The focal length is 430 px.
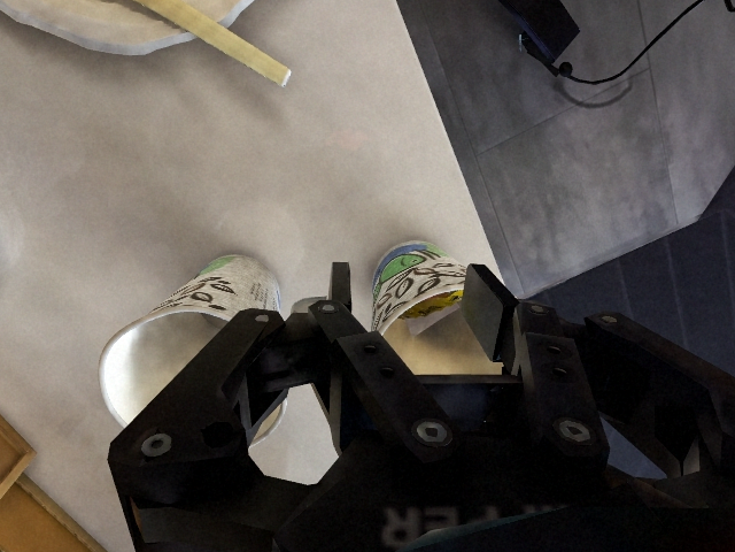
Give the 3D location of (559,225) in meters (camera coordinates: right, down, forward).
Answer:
(0.540, -0.137, 1.241)

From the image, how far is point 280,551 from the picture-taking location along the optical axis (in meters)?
0.061

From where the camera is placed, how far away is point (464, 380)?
0.334 ft

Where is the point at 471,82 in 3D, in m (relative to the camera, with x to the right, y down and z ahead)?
(0.252, -0.469, 1.080)

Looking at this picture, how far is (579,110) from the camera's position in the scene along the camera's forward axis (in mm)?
1129

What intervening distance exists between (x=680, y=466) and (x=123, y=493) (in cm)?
11.9

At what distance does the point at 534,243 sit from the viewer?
125.4cm

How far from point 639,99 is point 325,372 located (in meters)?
1.312

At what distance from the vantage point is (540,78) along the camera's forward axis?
1092mm

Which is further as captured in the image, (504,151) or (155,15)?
(504,151)

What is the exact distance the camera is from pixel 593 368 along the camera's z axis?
12.5cm

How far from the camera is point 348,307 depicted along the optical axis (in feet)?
0.434

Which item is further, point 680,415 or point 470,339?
point 470,339

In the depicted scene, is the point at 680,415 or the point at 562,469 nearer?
the point at 562,469

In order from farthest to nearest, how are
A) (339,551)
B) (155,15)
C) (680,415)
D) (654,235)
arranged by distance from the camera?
(654,235) > (155,15) > (680,415) > (339,551)

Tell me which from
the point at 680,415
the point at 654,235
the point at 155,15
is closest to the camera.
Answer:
the point at 680,415

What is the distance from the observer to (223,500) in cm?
7.3

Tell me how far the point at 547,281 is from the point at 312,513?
1.349 metres

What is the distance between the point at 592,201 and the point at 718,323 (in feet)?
2.115

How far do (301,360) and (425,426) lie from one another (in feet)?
0.175

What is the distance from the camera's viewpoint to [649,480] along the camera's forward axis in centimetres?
8.3

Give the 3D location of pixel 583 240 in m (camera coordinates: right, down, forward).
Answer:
(0.620, -0.097, 1.265)

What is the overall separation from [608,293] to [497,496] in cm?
145.1
